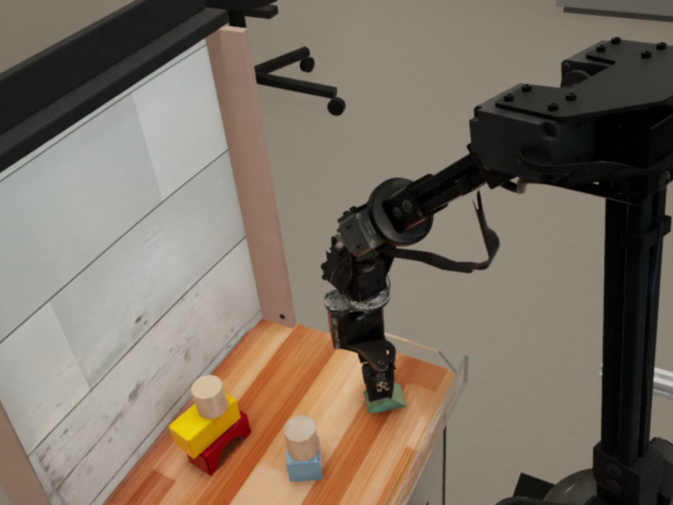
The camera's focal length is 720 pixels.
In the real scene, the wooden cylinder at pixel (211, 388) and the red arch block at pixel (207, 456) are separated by 6.8cm, point to point.
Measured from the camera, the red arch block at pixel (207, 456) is 66.4cm away.
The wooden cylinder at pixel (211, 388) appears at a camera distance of 64.9cm.
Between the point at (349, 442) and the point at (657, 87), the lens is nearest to the point at (657, 87).
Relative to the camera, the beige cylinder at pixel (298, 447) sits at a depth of 63.6cm.
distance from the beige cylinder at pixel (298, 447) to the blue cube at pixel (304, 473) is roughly 3.8cm
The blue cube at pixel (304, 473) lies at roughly 65.9cm from the camera.
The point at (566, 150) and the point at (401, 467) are 43.6cm apart.
